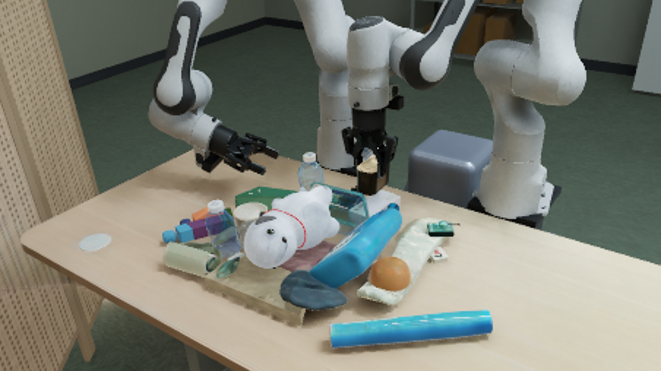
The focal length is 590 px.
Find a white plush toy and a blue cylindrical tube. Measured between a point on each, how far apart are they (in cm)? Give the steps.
White plush toy: at (296, 231), depth ≈ 120.1 cm
Blue cylindrical tube: at (379, 326), depth ≈ 103.9 cm
Offset in the image plane ≈ 22.7 cm
Depth offset = 120.1 - 103.9 = 16.2 cm
Straight-line distance = √(offset in the image plane² + depth offset²) = √(22.7² + 16.2²) = 27.9 cm
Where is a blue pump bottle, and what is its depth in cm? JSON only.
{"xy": [376, 231], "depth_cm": 118.5}
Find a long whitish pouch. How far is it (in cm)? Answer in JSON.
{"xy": [416, 240], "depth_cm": 130.1}
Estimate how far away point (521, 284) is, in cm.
119.9
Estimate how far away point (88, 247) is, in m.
1.355
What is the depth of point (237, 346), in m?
1.067
